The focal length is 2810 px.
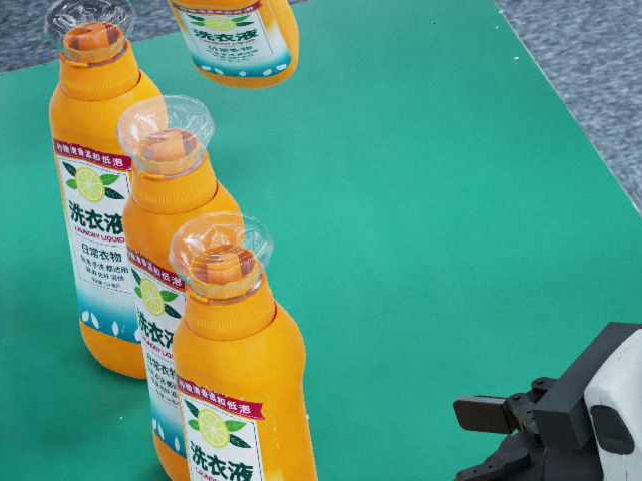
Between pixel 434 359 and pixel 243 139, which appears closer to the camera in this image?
pixel 434 359

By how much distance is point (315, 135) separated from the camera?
235.2 cm

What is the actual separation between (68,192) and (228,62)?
0.869ft

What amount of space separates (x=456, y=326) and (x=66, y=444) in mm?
308

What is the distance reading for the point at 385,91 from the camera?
2.397 metres

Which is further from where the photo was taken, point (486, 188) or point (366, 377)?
point (486, 188)

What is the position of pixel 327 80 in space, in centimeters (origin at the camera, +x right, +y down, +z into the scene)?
(0.6, -13.8, 242.0)

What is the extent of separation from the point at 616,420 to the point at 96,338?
0.638m

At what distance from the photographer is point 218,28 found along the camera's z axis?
7.097ft

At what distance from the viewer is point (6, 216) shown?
2.301 meters

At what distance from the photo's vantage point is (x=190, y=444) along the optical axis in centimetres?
180.2

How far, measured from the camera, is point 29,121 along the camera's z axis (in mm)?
2415

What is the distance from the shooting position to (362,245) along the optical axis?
221.8 cm

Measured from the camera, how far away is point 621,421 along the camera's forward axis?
1.555 m

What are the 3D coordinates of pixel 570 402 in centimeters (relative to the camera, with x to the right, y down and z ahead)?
(13.9, 9.0, 156.6)

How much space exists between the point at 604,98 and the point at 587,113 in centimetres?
4.2

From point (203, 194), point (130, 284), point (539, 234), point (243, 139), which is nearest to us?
point (203, 194)
